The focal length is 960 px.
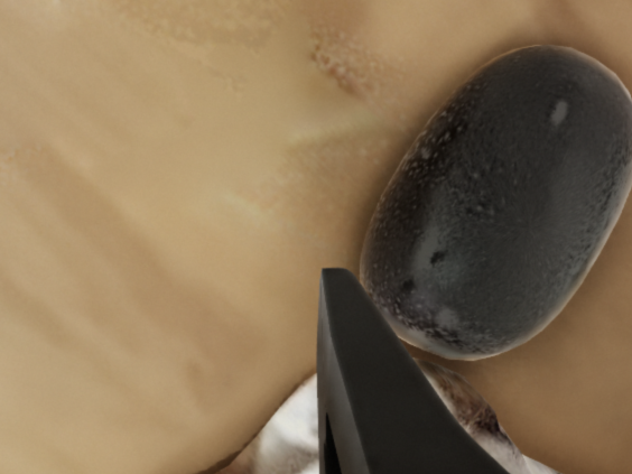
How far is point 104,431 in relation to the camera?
27.3cm

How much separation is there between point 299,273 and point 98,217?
0.061 meters

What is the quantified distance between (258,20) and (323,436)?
0.635 ft

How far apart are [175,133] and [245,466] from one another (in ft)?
0.313

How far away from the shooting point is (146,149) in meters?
0.267

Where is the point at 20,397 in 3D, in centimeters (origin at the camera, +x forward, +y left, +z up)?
(26.6, 8.3, -4.5)

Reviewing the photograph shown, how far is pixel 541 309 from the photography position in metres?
0.261

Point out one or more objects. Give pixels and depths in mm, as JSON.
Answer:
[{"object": "black mouse", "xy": [526, 225], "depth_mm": 254}]

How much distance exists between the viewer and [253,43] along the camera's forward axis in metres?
0.271

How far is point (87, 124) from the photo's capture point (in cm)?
26.2

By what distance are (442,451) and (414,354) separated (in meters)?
0.229

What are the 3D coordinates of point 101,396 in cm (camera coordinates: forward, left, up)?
(27.2, 6.1, -4.5)

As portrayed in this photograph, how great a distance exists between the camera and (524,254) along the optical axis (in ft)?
0.835

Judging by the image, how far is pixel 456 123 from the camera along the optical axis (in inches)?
10.41

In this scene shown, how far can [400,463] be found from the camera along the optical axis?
0.064 metres
